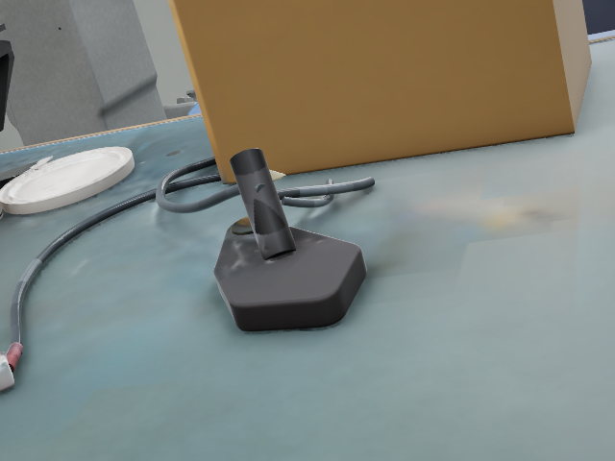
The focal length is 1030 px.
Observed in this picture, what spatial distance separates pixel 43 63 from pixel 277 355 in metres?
1.043

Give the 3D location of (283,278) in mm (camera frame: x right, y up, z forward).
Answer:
(-13, -27, 592)

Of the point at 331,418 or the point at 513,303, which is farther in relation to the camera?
the point at 513,303

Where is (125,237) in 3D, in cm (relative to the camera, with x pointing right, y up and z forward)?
(-13.8, -0.5, 78.3)

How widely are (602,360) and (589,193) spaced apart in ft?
0.632

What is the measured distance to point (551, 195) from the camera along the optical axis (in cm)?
64.6

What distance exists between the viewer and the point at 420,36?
2.408ft

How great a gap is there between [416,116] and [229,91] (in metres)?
0.147

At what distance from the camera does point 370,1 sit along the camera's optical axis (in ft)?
2.407

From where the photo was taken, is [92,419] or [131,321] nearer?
[92,419]

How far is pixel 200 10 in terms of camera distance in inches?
30.57

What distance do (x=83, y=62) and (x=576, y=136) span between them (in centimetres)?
89.5

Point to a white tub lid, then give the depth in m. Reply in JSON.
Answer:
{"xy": [54, 190], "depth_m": 0.926}

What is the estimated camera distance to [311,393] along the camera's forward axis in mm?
504

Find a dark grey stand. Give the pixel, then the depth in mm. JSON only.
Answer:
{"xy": [271, 253], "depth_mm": 619}

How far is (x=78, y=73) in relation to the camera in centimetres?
145.9

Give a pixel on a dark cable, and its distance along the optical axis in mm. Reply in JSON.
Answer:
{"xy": [98, 217], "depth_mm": 827}

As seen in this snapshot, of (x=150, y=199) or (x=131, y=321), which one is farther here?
(x=150, y=199)

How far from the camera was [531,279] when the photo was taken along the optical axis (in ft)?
1.809

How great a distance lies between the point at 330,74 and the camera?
2.514 feet
